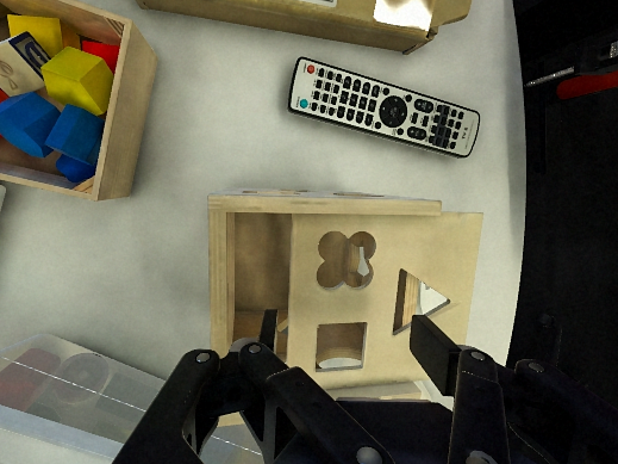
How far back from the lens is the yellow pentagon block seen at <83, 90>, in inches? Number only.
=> 7
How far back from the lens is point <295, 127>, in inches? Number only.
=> 11
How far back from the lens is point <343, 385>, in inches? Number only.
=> 8
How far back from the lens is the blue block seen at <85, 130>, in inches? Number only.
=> 8
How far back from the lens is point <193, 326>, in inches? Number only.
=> 12
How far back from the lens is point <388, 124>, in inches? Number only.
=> 11
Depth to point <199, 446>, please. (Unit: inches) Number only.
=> 4
